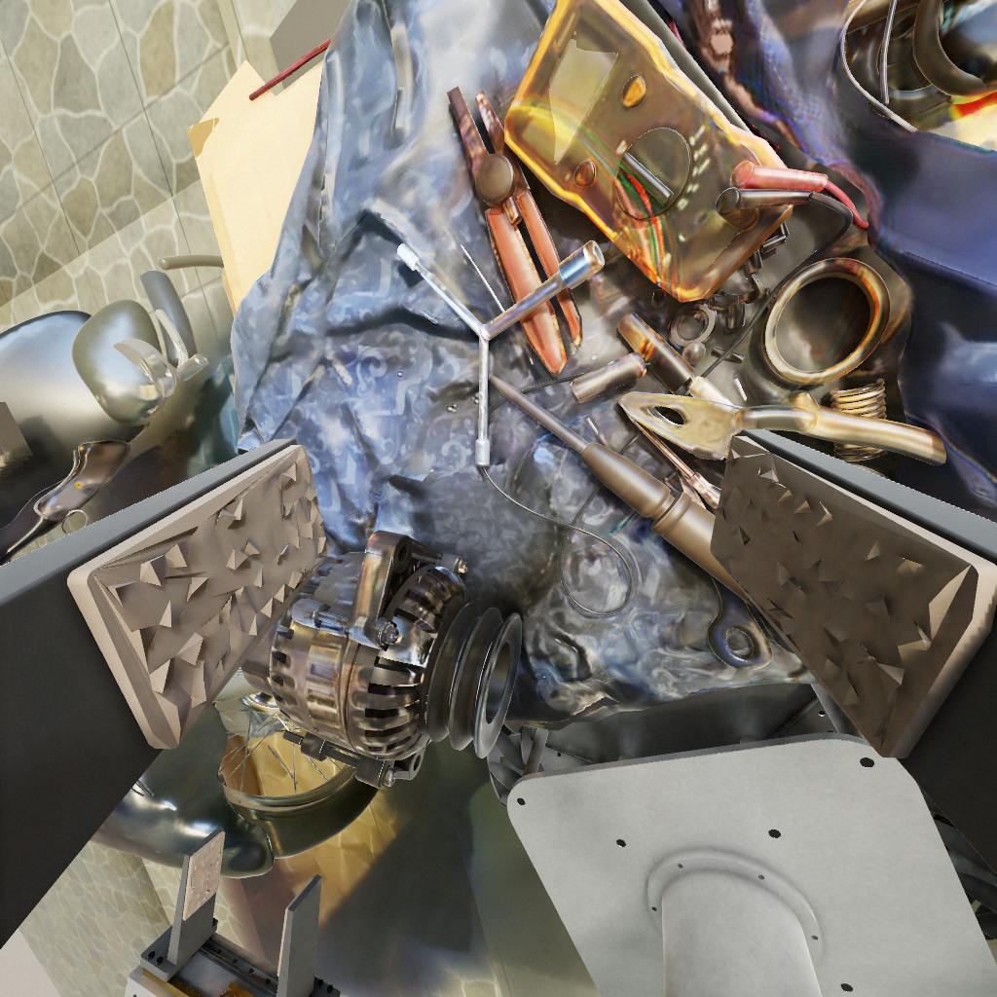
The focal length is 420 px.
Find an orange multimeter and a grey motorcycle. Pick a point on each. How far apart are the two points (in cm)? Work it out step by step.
Orange multimeter: at (574, 122), depth ≈ 22.1 cm
Grey motorcycle: at (109, 365), depth ≈ 65.6 cm
Offset in the image plane ≈ 65.2 cm
Depth offset = 65.6 − 22.1 = 43.5 cm
Straight-line distance = √(offset in the image plane² + depth offset²) = √(65.2² + 43.5²) = 78.4 cm
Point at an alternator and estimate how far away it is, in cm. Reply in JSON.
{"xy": [421, 665], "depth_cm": 25.0}
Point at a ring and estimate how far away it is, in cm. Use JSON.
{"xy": [852, 266], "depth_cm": 21.4}
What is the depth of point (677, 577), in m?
0.29
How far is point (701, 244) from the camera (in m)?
0.21
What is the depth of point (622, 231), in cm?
22.9
